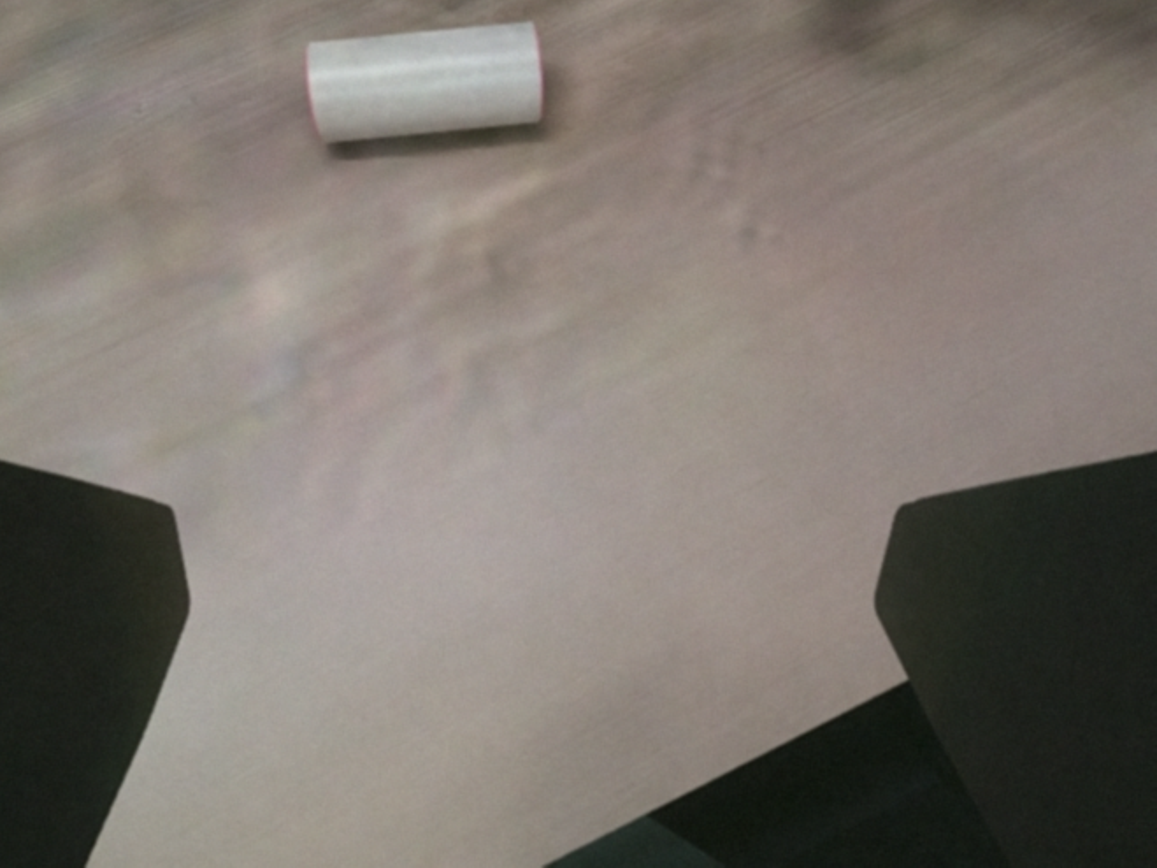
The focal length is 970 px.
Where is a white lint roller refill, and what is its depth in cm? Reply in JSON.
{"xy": [353, 90], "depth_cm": 41.3}
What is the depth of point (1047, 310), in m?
0.416
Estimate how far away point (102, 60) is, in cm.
46.7
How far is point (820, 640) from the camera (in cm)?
37.1
